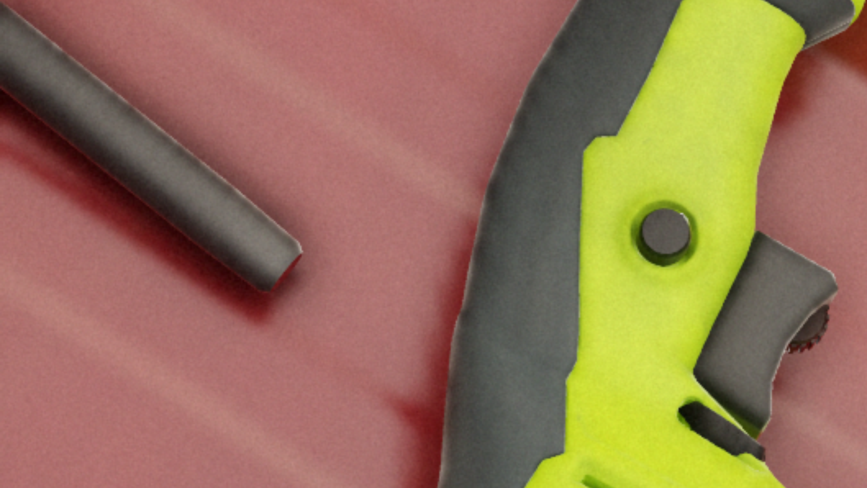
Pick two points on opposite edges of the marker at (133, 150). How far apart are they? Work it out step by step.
Physical size ≈ 1.5 cm
Endpoints: (113, 176), (155, 123)
Size in the image = √((155 - 113)² + (176 - 123)²) = 68 px
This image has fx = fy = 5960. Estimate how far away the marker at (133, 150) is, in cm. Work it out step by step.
Distance from the camera = focal length × physical size / size in the image = 5960 × 1.5 / 68 = 131.5 cm
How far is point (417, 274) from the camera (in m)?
1.29
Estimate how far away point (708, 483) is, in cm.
123.2
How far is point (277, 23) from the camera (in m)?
1.30
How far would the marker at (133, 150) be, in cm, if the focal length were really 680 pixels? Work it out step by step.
Distance from the camera = focal length × physical size / size in the image = 680 × 1.5 / 68 = 15.0 cm
